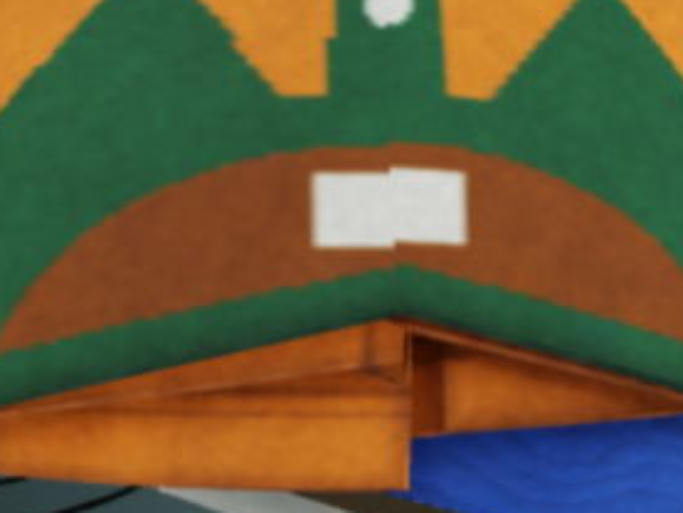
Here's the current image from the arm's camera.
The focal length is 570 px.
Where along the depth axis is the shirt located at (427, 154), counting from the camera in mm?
93 millimeters
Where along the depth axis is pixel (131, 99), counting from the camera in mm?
93 millimeters
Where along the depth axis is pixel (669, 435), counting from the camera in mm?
111 millimeters
